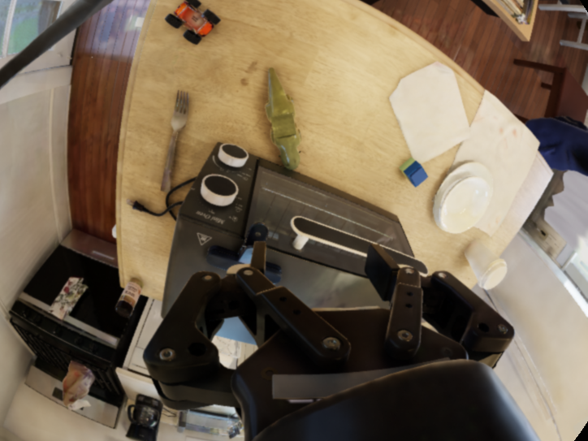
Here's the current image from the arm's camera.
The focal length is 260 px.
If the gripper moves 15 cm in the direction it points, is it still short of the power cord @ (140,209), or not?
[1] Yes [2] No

[1] Yes

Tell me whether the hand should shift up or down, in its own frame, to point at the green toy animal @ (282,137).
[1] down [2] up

[2] up

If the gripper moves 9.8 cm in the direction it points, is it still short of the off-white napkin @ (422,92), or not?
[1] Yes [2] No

[1] Yes

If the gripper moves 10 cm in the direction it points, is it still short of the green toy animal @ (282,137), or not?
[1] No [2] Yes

[2] Yes

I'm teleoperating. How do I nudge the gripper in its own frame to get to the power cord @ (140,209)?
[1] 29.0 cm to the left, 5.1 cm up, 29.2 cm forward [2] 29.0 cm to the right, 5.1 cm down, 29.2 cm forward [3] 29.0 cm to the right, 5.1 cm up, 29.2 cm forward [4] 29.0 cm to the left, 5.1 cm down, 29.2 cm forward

[4] 29.0 cm to the left, 5.1 cm down, 29.2 cm forward

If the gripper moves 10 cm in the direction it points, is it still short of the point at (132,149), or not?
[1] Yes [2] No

[1] Yes

